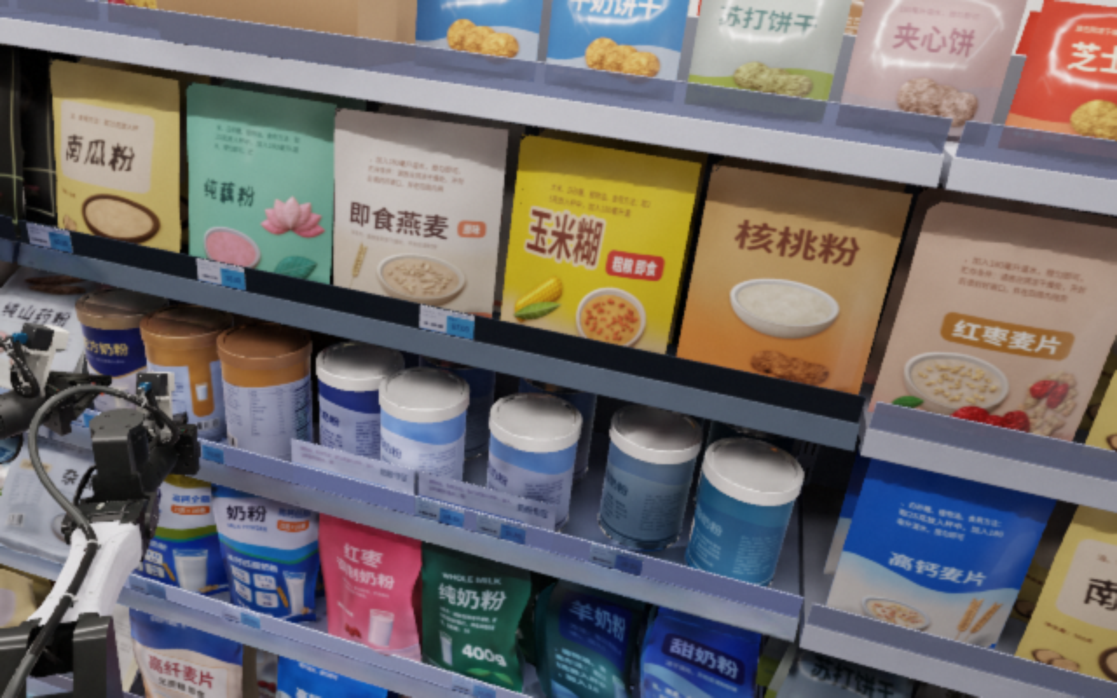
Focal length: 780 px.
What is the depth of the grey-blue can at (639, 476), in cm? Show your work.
True size ≈ 11.9 cm
Edges: (605, 469), (688, 488)
Size in the image = √((688 − 605)² + (488 − 469)²) = 85 px
Distance = focal length × true size / size in the image = 780 × 11.9 / 85 = 109.2 cm
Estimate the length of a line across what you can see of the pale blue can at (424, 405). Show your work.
True size ≈ 16.1 cm
Edges: (424, 366), (424, 470)
Size in the image = 470 − 366 = 104 px
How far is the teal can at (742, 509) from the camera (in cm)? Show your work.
True size ≈ 18.9 cm
Edges: (725, 575), (761, 441)
Size in the image = √((761 − 725)² + (575 − 441)²) = 139 px
Distance = focal length × true size / size in the image = 780 × 18.9 / 139 = 106.1 cm
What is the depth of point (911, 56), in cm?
81.7
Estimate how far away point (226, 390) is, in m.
1.160
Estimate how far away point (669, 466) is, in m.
1.055
